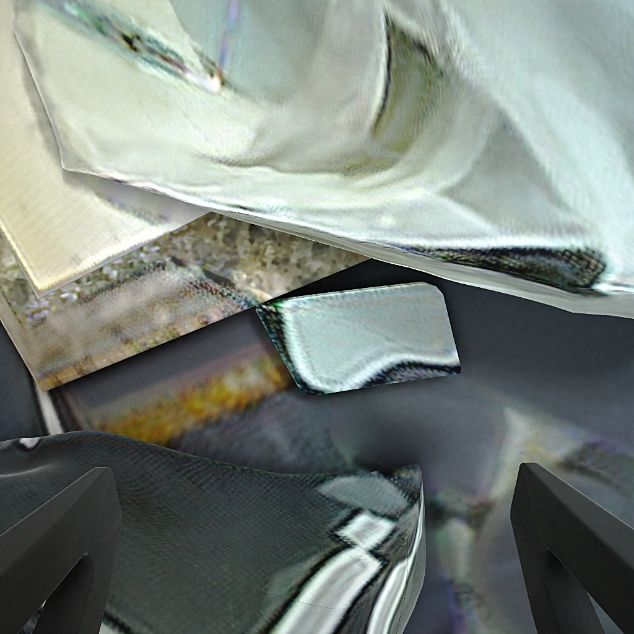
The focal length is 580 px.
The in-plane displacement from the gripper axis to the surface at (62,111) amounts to 3 inches to the left and 2 inches up.
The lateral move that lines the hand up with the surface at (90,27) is 3 inches to the left.
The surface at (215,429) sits 5 inches from the gripper's fingertips.
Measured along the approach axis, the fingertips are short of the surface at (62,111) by 4 inches.
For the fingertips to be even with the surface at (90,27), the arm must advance 5 inches.
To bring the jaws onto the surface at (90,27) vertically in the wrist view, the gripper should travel 3 inches up.
